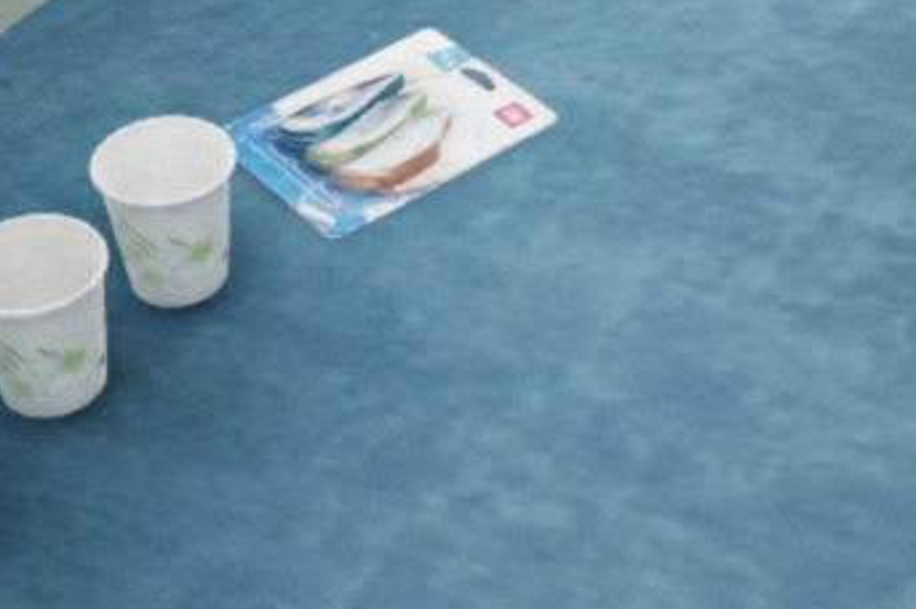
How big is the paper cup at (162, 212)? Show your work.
Real size ≈ 10.0 cm
Edge pixels: (162, 117), (162, 307)
Size in pixels = 307 − 117 = 190 px
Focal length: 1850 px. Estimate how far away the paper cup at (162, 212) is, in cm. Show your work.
Distance = focal length × real size ÷ size in pixels = 1850 × 10.0 ÷ 190 = 97.4 cm
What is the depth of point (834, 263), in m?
1.047
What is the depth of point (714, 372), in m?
0.974
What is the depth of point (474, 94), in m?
1.141
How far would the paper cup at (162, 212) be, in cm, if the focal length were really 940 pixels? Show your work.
Distance = focal length × real size ÷ size in pixels = 940 × 10.0 ÷ 190 = 49.5 cm
